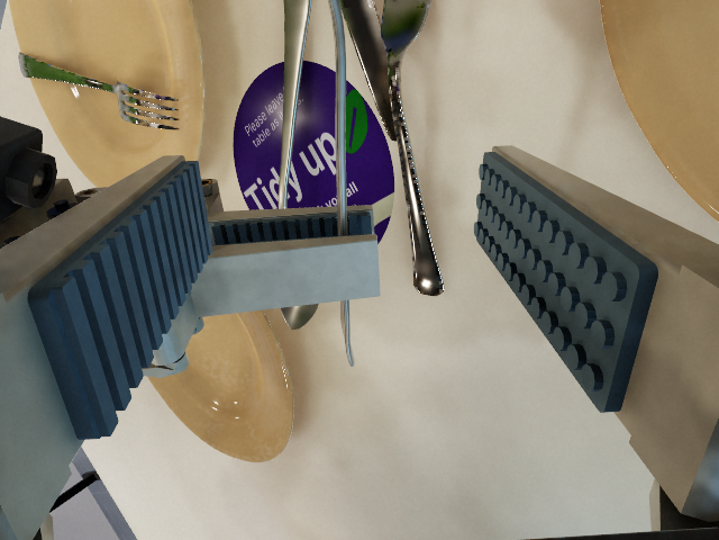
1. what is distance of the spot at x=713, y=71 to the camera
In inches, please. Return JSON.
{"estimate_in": 6.0}
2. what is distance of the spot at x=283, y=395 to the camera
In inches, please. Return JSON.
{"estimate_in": 14.0}
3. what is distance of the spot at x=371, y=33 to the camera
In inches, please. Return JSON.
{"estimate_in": 9.0}
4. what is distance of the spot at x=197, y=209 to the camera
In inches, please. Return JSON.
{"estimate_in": 3.6}
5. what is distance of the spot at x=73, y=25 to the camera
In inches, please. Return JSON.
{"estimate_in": 14.4}
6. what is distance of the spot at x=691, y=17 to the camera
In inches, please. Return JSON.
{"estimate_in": 5.9}
